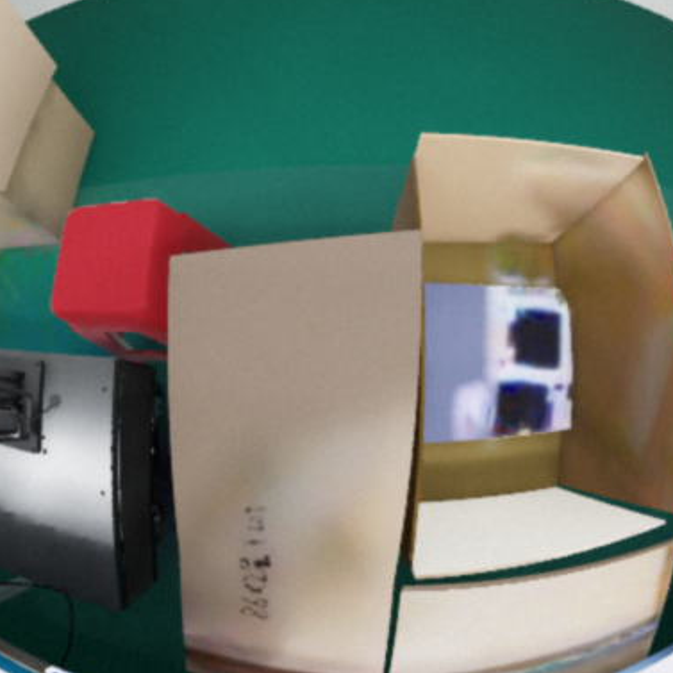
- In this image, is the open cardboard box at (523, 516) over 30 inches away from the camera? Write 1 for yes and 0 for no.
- 0
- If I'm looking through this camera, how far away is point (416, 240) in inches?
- 16.3 inches
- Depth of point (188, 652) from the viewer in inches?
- 14.0 inches
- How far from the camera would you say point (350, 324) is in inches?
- 15.8 inches
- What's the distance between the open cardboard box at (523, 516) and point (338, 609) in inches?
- 13.5 inches
